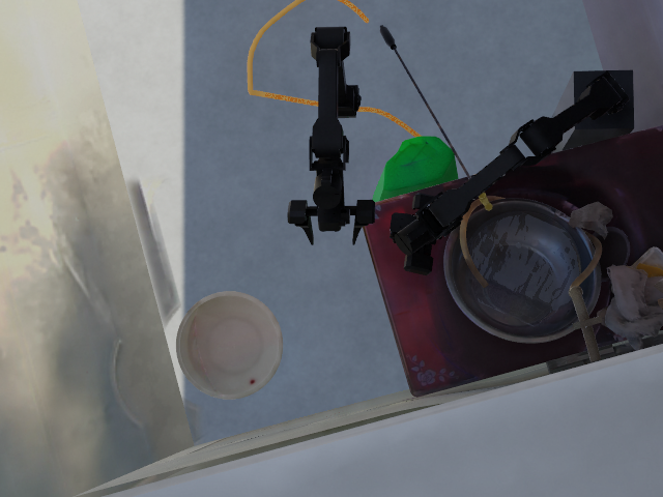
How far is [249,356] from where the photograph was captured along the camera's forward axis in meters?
4.358

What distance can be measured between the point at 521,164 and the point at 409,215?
305 mm

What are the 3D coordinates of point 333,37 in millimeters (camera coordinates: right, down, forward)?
(3, -450, 2991)

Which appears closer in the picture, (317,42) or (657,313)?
(317,42)

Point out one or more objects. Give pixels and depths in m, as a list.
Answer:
- tan rubber hose (465, 216): 3.264 m
- bowl (248, 346): 4.361 m
- orange hose (298, 1): 4.404 m
- crumpled grey-beige scrap (594, 215): 3.295 m

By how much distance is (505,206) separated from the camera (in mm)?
3322

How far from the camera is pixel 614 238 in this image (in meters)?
3.324

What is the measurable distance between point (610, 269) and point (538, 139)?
1.365 feet

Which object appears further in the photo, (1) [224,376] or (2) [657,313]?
(1) [224,376]

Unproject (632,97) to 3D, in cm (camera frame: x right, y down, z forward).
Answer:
(71.5, -35.8, 332.8)

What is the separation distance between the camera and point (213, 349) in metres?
4.369

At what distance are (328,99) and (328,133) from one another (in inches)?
2.89

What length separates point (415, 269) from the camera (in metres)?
3.162

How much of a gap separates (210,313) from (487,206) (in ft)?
4.667

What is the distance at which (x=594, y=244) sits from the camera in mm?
3303

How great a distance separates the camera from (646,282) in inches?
128.38

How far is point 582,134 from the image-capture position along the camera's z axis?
11.185 ft
